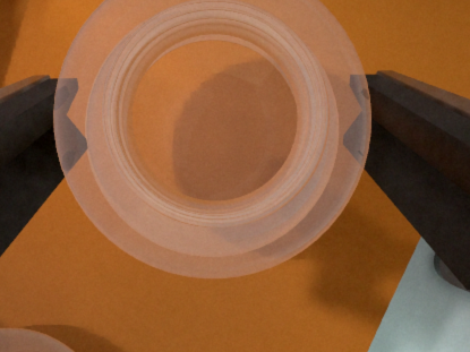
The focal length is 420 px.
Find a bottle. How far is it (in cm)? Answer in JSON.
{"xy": [167, 163], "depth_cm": 20.9}
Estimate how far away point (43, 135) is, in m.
0.10
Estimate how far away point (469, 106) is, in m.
0.08
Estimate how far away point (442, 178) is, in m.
0.08
